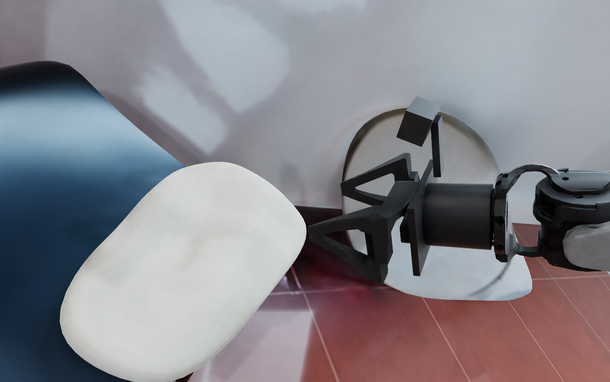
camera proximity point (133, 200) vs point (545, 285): point (133, 200)
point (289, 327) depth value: 99.6 centimetres
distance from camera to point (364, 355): 104.3 centimetres
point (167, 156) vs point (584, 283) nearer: point (167, 156)
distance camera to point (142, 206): 47.9 centimetres
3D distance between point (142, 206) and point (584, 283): 199.8 centimetres
